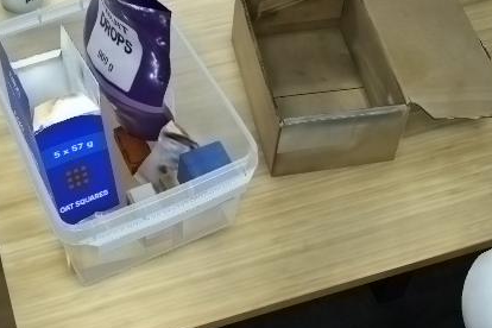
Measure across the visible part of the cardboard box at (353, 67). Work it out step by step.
True size ≈ 30.8 cm
Edges: (243, 83), (484, 48)
Size in the image = sqrt((484 - 243)^2 + (83 - 48)^2) = 244 px
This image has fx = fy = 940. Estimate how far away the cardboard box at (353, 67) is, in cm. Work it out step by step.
Depth = focal length * true size / size in the image = 940 * 30.8 / 244 = 118.7 cm
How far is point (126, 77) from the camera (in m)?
1.099
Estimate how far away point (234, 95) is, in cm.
126.4
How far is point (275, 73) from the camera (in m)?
1.283
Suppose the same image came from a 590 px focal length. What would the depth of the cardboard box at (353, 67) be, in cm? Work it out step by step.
Depth = focal length * true size / size in the image = 590 * 30.8 / 244 = 74.5 cm
